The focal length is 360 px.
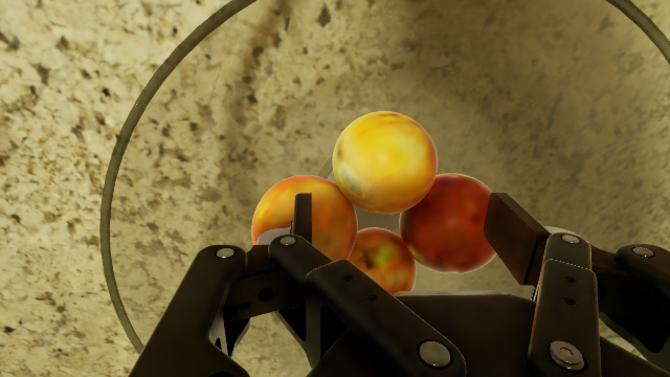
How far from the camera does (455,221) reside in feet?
0.68

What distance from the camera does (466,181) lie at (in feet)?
0.72

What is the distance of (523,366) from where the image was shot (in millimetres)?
74

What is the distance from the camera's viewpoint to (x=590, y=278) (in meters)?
0.09

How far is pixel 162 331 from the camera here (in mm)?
78

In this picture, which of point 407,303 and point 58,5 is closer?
point 407,303

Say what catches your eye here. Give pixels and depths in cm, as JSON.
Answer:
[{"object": "round fruit", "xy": [391, 147], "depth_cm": 18.7}]

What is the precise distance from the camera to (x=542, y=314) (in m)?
0.08

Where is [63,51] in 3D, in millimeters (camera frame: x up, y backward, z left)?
(87, -232, 173)

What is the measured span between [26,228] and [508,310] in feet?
1.11

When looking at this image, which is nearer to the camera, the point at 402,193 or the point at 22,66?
the point at 402,193

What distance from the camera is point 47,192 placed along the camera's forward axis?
0.27 metres

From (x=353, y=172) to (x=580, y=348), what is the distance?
135mm

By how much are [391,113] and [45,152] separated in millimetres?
242

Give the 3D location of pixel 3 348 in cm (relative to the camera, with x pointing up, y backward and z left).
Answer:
(-14.3, -32.6, 29.6)

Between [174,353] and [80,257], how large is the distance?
27.9cm

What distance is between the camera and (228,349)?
102mm

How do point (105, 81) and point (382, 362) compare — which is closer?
point (382, 362)
